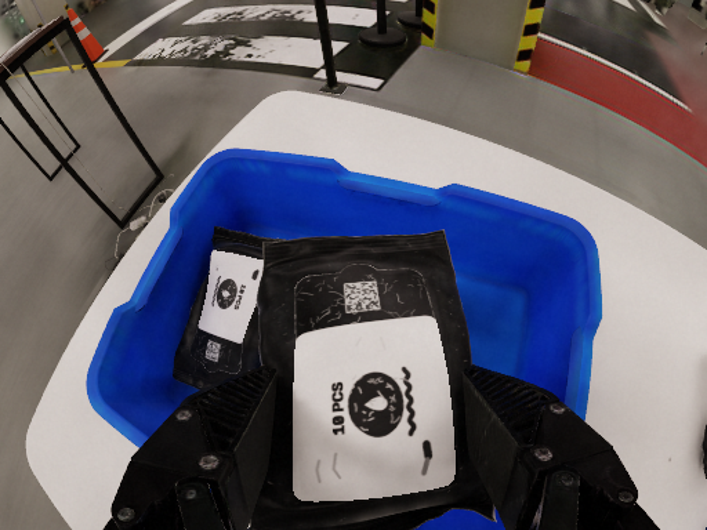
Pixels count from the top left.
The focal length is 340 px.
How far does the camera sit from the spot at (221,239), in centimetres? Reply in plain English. The depth of the spot at (221,239) is 27.4 cm.
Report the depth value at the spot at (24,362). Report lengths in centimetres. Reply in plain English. The depth of the spot at (24,362) is 103.4 cm.
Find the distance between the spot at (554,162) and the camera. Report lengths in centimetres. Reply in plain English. In camera coordinates, the spot at (554,162) has a depth of 134.2 cm.
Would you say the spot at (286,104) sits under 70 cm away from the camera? yes
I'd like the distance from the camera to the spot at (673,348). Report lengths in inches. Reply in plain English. The distance between the lens and the spot at (673,348) is 8.7 in.
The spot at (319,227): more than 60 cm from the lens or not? no
